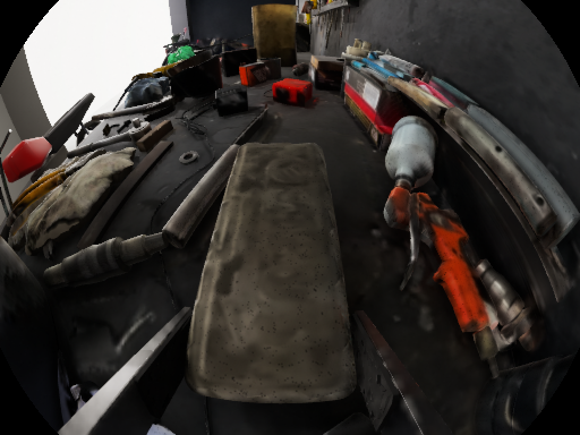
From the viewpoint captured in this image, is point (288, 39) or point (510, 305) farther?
point (288, 39)

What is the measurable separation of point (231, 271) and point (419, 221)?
146 mm

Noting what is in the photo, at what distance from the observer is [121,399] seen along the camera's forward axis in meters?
0.033

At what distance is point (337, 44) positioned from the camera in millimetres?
502

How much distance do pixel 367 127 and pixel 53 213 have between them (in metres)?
0.445

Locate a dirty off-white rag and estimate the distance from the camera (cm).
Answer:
(76, 201), 16.9 cm

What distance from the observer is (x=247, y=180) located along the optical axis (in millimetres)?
137

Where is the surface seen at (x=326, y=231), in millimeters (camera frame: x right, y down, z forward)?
(19, 7, 112)

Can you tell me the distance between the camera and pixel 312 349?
0.075 meters

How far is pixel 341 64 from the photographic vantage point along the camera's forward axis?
0.360 metres

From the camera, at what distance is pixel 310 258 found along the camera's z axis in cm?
10.1

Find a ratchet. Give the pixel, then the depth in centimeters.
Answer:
(141, 133), 26.5 centimeters

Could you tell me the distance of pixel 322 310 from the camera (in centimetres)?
8.5

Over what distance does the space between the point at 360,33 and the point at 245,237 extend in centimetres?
51.1

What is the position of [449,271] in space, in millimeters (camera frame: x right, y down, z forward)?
(118, 40, 129)

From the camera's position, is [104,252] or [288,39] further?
[288,39]

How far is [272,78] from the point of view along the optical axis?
471mm

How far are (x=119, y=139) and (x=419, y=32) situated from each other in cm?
48.6

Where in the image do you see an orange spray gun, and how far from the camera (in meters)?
(477, 303), 0.113 meters

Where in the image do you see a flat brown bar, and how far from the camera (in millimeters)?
(109, 214), 181 millimeters

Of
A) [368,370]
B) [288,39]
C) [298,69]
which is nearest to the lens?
[368,370]
